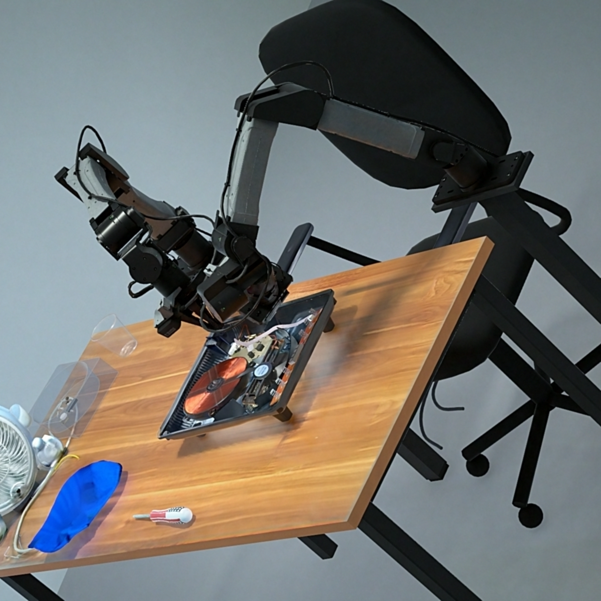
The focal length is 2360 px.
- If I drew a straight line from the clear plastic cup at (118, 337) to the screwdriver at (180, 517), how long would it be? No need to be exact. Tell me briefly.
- ~0.7 meters
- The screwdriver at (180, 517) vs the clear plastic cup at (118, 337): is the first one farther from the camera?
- No.
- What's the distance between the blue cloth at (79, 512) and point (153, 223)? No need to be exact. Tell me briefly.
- Estimated: 0.6 meters.
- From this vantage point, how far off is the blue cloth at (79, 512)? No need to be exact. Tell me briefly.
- The blue cloth at (79, 512) sits about 4.3 meters away.
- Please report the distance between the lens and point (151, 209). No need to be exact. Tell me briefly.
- I'd say 4.6 meters.
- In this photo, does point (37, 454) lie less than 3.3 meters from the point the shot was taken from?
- No.
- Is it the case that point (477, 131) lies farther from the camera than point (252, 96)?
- Yes.
